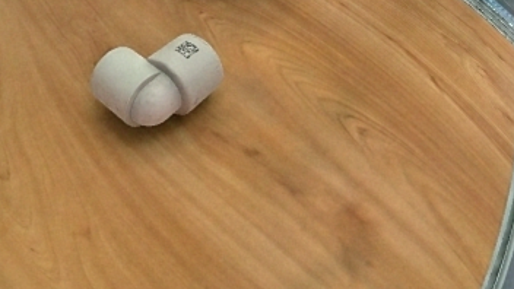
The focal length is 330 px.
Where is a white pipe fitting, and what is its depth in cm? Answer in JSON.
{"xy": [149, 92], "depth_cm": 15.8}
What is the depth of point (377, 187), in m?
0.180
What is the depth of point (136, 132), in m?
0.181
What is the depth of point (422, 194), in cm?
18.1
